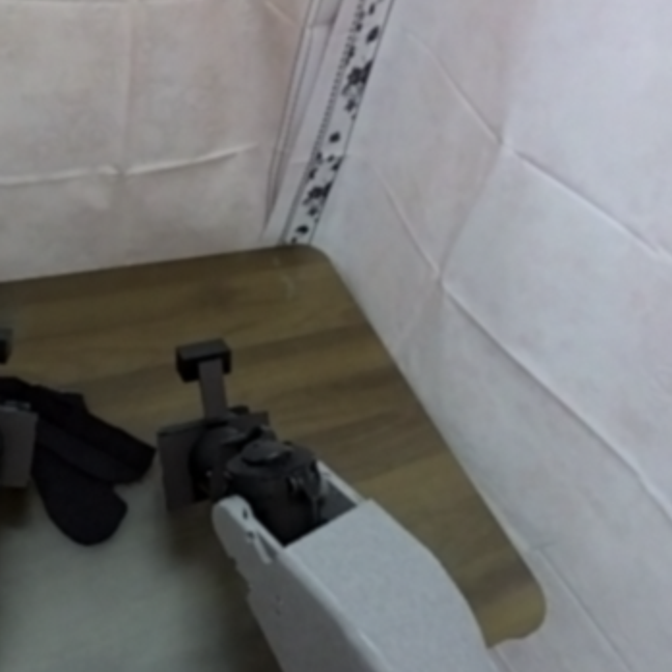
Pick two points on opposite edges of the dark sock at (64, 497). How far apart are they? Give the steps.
Physical size ≈ 9.9 cm
Opposite edges: (32, 480), (119, 526)
Size in pixels = √((119 − 32)² + (526 − 480)²) = 98 px
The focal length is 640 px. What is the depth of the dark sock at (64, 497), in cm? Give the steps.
Distance from the camera = focal length × physical size ÷ size in pixels = 640 × 9.9 ÷ 98 = 64.7 cm
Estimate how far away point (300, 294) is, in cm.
92.7
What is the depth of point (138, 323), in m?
0.813
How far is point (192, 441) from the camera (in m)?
0.552
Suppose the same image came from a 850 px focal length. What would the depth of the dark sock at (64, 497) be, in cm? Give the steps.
Distance from the camera = focal length × physical size ÷ size in pixels = 850 × 9.9 ÷ 98 = 85.9 cm
